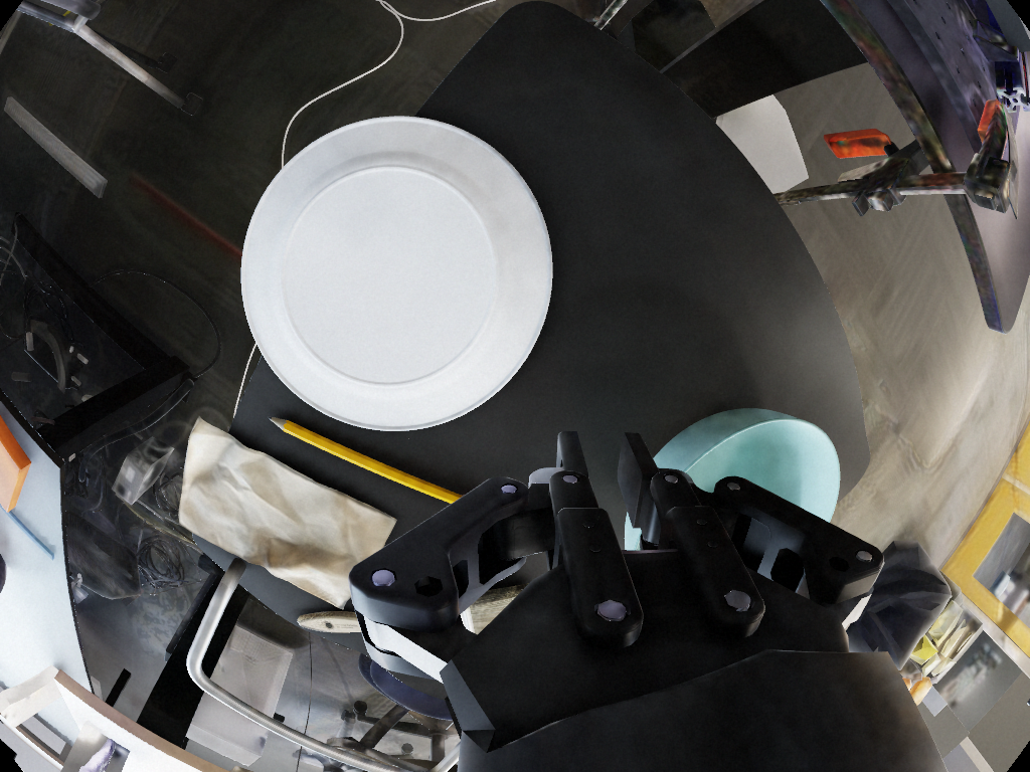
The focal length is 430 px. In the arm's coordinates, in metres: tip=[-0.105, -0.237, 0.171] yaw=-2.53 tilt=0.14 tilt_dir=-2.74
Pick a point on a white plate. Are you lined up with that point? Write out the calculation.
White plate: at (361, 317)
Spot straight below the gripper: (550, 378)
Offset right in the picture ≈ -0.111 m
Offset up in the picture ≈ 0.041 m
Picture right, in the arm's axes = (cos(yaw), sin(yaw)) = (cos(-2.53), sin(-2.53)) = (-0.819, -0.574)
Picture up, in the arm's axes = (-sin(yaw), cos(yaw)) = (0.574, -0.819)
Move = offset right × picture right + offset up × picture up = -0.111 × (-0.819, -0.574) + 0.041 × (0.574, -0.819) = (0.114, 0.030) m
Goal = tip + move = (-0.105, -0.237) + (0.114, 0.030) = (0.009, -0.207) m
Length of the move = √(0.114² + 0.030²) = 0.118 m
Lined up (within 0.02 m)? 0.118 ≥ 0.02, so no
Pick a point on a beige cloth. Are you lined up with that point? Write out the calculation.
Beige cloth: at (280, 524)
Spot straight below the gripper: (550, 378)
Offset right in the picture ≈ -0.197 m
Offset up in the picture ≈ -0.110 m
Picture right, in the arm's axes = (cos(yaw), sin(yaw)) = (cos(-2.53), sin(-2.53)) = (-0.819, -0.574)
Picture up, in the arm's axes = (-sin(yaw), cos(yaw)) = (0.574, -0.819)
Move = offset right × picture right + offset up × picture up = -0.197 × (-0.819, -0.574) + (-0.110) × (0.574, -0.819) = (0.098, 0.203) m
Goal = tip + move = (-0.105, -0.237) + (0.098, 0.203) = (-0.007, -0.034) m
Length of the move = √(0.098² + 0.203²) = 0.225 m
Lined up (within 0.02 m)? 0.225 ≥ 0.02, so no
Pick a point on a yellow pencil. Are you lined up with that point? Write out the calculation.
Yellow pencil: at (385, 469)
Spot straight below the gripper: (550, 378)
Offset right in the picture ≈ -0.106 m
Offset up in the picture ≈ -0.059 m
Picture right, in the arm's axes = (cos(yaw), sin(yaw)) = (cos(-2.53), sin(-2.53)) = (-0.819, -0.574)
Picture up, in the arm's axes = (-sin(yaw), cos(yaw)) = (0.574, -0.819)
Move = offset right × picture right + offset up × picture up = -0.106 × (-0.819, -0.574) + (-0.059) × (0.574, -0.819) = (0.053, 0.109) m
Goal = tip + move = (-0.105, -0.237) + (0.053, 0.109) = (-0.052, -0.128) m
Length of the move = √(0.053² + 0.109²) = 0.121 m
Lined up (within 0.02 m)? 0.121 ≥ 0.02, so no
